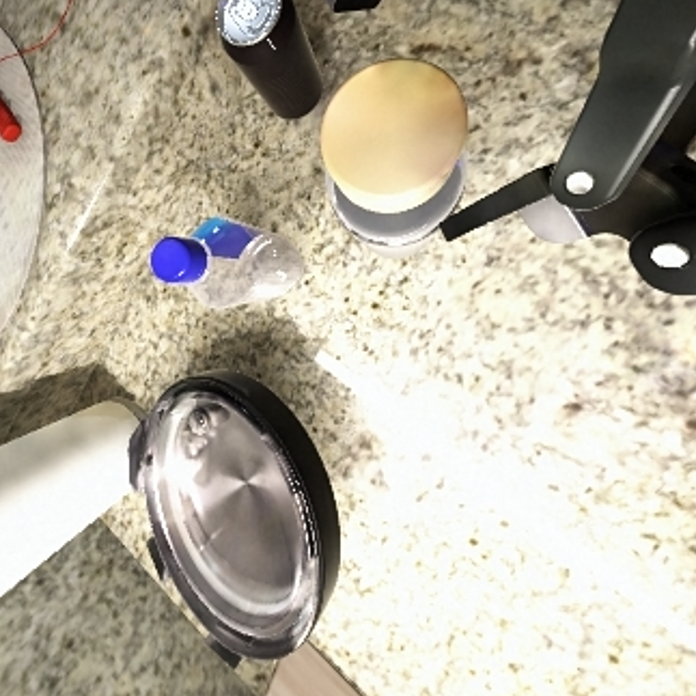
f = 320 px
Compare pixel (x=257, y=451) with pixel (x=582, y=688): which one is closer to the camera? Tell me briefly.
pixel (x=257, y=451)

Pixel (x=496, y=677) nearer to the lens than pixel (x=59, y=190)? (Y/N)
N

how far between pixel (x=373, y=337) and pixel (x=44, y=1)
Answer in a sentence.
I get 46.6 cm.

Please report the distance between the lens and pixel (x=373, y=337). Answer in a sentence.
It's roughly 34.8 cm from the lens.

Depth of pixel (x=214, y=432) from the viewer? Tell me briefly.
Maybe 35.3 cm.

